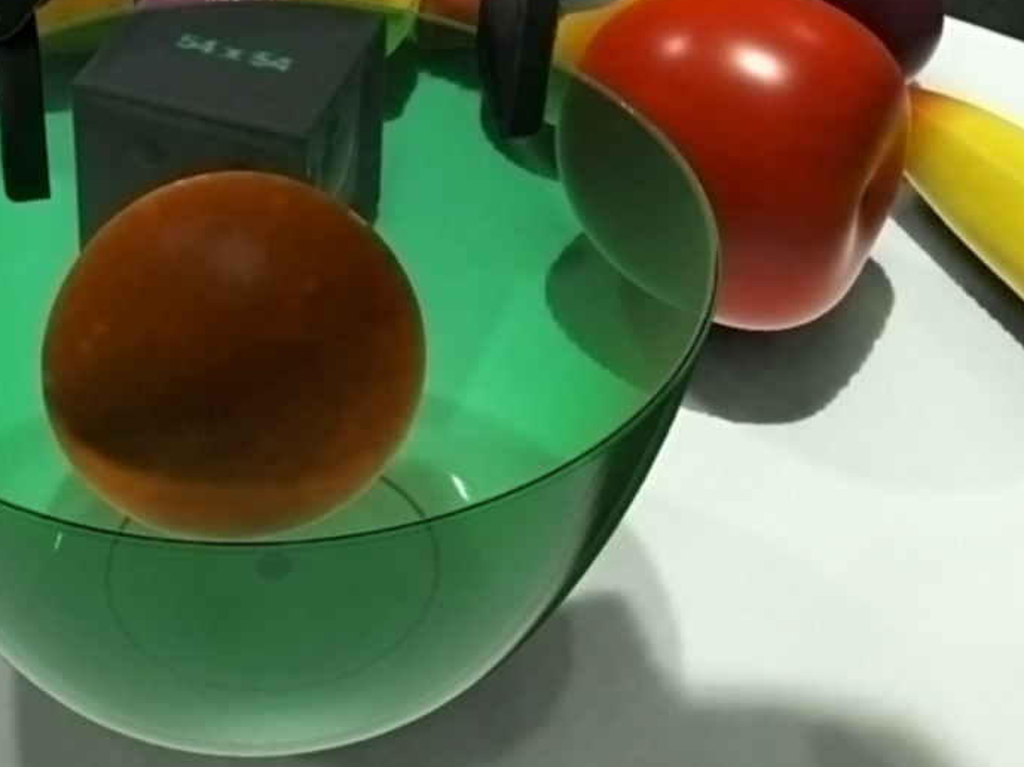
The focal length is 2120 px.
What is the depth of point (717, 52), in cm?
44.4
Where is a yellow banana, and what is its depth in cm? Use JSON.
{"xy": [1008, 191], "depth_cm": 48.7}
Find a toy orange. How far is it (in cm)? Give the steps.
Pixel: (272, 315)
Edges: (41, 356), (426, 356)
Size in the image = 426 - 41 = 385 px
True size ≈ 6.9 cm
Distance from the camera = focal length × true size / size in the image = 2120 × 6.9 / 385 = 38.0 cm
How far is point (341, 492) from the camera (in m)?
0.384
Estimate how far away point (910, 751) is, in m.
0.383
